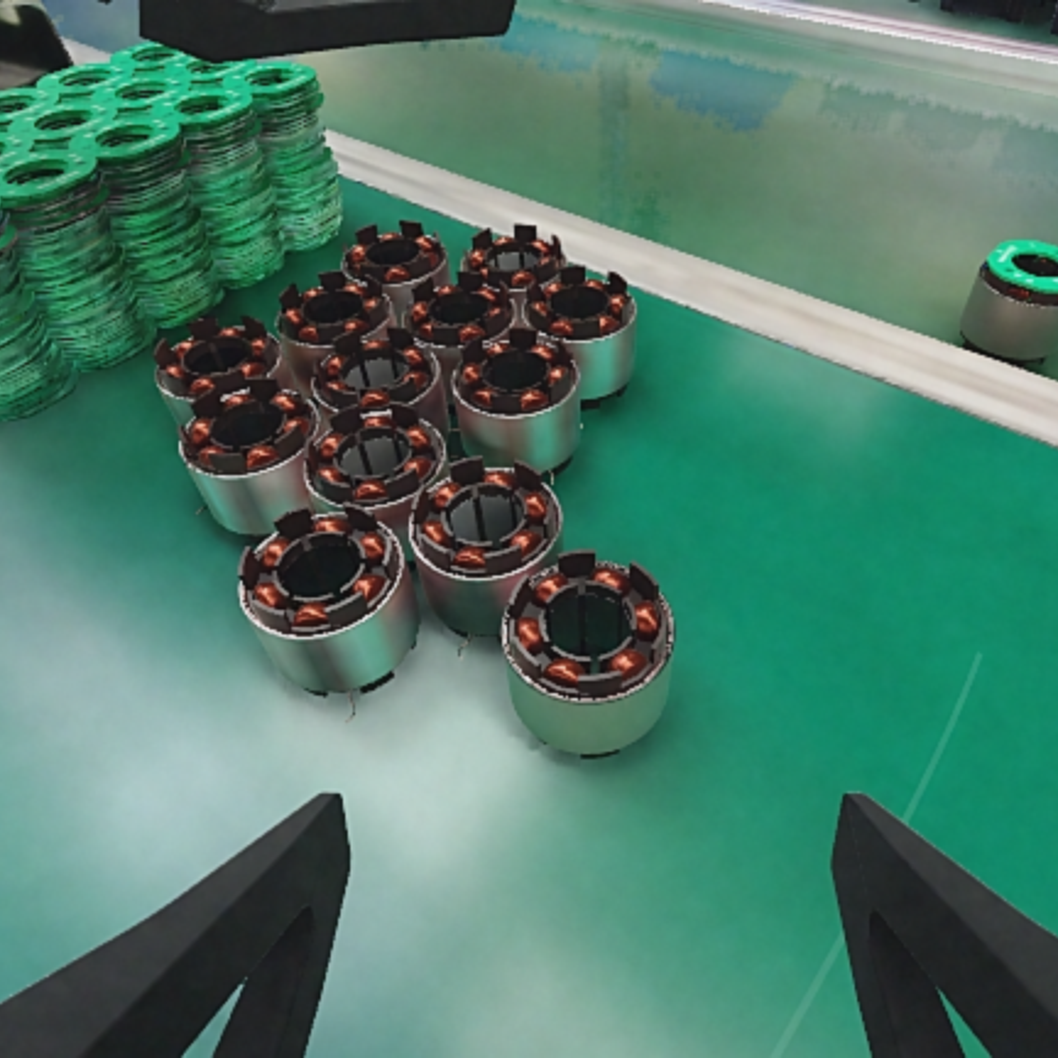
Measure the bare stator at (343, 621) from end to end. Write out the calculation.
True size ~ 5.7 cm
Edge pixels: (289, 511), (376, 687)
Size in pixels = sqrt((376 - 289)**2 + (687 - 511)**2) = 196 px
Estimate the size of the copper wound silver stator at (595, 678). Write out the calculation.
True size ~ 5.5 cm
Edge pixels: (574, 551), (608, 756)
Size in pixels = sqrt((608 - 574)**2 + (756 - 551)**2) = 208 px
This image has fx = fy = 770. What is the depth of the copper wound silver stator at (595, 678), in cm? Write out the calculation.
Distance from the camera = focal length * true size / size in pixels = 770 * 5.5 / 208 = 20.4 cm
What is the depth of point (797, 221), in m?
0.458
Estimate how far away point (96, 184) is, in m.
0.299
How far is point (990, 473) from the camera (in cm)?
28.3
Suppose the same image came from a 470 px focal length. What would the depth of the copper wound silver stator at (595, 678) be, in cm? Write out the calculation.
Distance from the camera = focal length * true size / size in pixels = 470 * 5.5 / 208 = 12.4 cm
